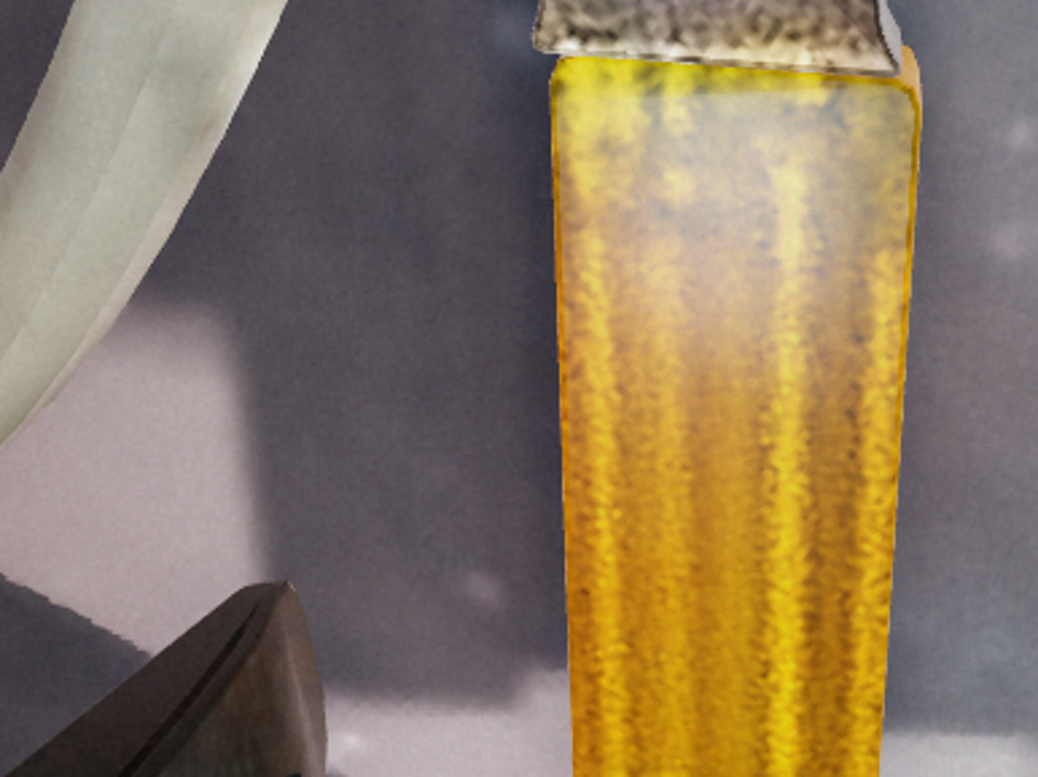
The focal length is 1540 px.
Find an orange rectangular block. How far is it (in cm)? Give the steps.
Location: (670, 393)
Edge pixels: (556, 291), (910, 291)
Apparent size = 910 - 556 = 354 px
Actual size: about 2.4 cm
Depth = focal length * actual size / apparent size = 1540 * 2.4 / 354 = 10.4 cm
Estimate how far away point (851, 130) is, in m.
0.097
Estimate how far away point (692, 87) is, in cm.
9.7
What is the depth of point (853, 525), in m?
0.108
